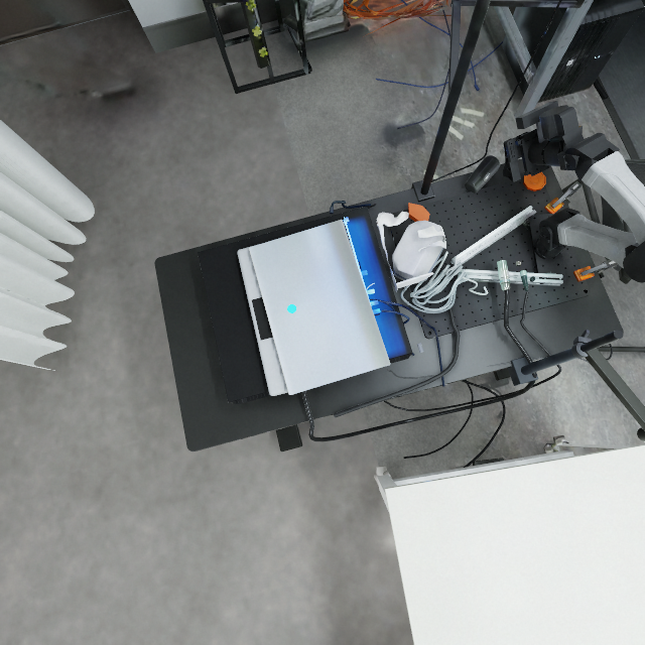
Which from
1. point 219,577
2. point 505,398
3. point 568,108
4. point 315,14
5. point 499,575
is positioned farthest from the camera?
point 315,14

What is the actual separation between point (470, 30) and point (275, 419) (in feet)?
3.146

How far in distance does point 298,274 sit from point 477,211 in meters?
0.556

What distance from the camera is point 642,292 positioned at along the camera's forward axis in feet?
6.480

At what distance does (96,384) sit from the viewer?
80.67 inches

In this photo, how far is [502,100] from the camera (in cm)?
224.2

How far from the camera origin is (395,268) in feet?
4.035

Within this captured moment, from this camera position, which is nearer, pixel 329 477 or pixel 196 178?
pixel 329 477

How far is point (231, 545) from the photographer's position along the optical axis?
1.852 meters

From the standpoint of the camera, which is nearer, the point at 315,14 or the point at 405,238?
the point at 405,238

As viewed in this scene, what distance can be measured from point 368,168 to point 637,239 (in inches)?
58.22

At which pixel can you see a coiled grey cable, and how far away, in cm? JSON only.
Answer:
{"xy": [453, 293], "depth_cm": 123.7}

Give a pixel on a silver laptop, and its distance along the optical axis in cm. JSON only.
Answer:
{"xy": [335, 309], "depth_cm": 114.2}

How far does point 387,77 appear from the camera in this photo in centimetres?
231.9

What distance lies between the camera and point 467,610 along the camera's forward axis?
1.092 meters

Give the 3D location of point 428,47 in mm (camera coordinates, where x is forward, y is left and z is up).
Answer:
(2343, -541, 1397)

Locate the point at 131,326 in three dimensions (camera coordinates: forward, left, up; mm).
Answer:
(2102, 872, -16)

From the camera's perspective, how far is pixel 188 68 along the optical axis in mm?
2418

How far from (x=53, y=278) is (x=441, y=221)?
1759 mm
